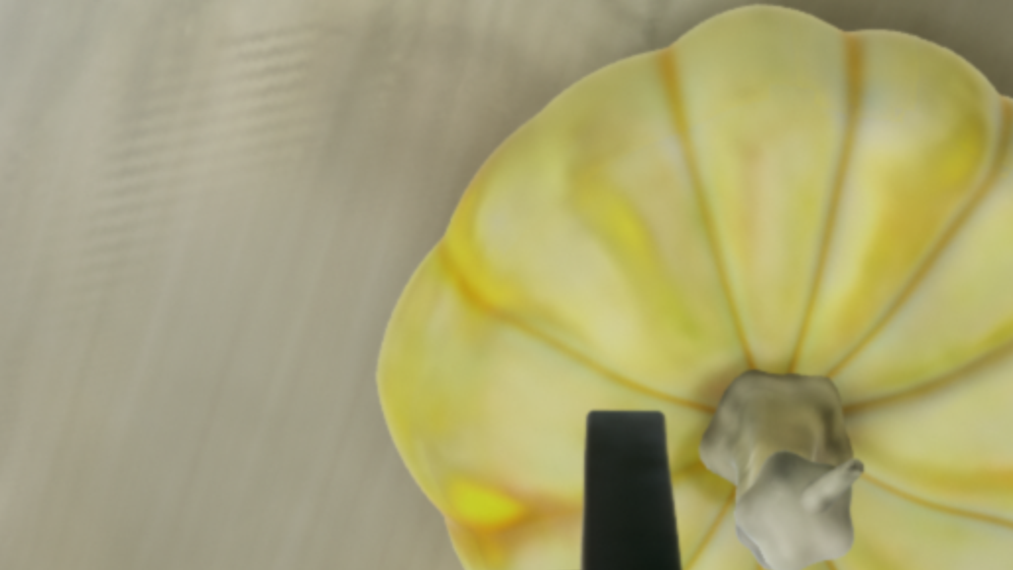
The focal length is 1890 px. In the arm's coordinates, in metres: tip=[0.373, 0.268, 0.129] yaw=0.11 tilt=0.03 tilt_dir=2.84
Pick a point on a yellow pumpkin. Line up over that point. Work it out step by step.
Yellow pumpkin: pixel (813, 203)
Going straight down, the gripper lands at: (797, 143)
Offset right in the picture: about 0.003 m
Offset up in the picture: about -0.009 m
Picture right, in the arm's axes = (cos(yaw), sin(yaw)) = (cos(0.11), sin(0.11)) = (0.994, 0.110)
Picture up, in the arm's axes = (-sin(yaw), cos(yaw)) = (-0.110, 0.994)
Move = offset right * picture right + offset up * picture up = 0.003 * (0.994, 0.110) + (-0.009) * (-0.110, 0.994) = (0.004, -0.009) m
New position = tip + move = (0.373, 0.268) + (0.004, -0.009) = (0.377, 0.259) m
Distance to move = sqrt(0.004^2 + (-0.009)^2) = 0.010 m
Lined up already (within 0.02 m)? 0.010 < 0.02, so yes
